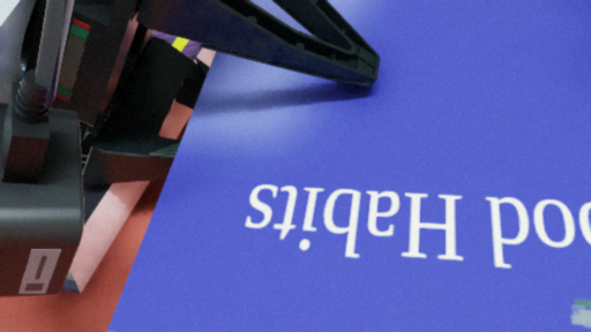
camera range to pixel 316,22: 0.231 m
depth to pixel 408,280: 0.179 m
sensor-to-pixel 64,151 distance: 0.179 m
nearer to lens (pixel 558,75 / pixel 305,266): Pixel 305,266
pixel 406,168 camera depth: 0.207 m
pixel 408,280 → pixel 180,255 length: 0.062 m
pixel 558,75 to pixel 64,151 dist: 0.161 m
